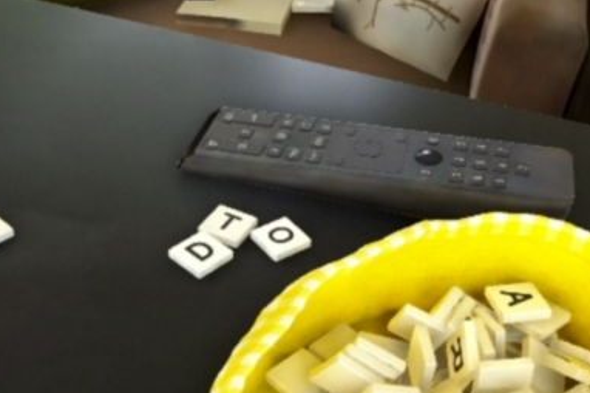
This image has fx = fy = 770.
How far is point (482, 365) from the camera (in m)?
0.250
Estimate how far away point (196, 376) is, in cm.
27.3
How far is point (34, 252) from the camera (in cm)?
31.0
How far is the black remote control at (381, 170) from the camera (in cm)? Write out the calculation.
Physical size ≈ 17.3 cm
Opposite edges: (188, 146), (574, 194)
Apparent size = √((574 − 188)² + (194 − 146)²) = 389 px
Distance = focal length × physical size / apparent size = 770 × 17.3 / 389 = 34.2 cm
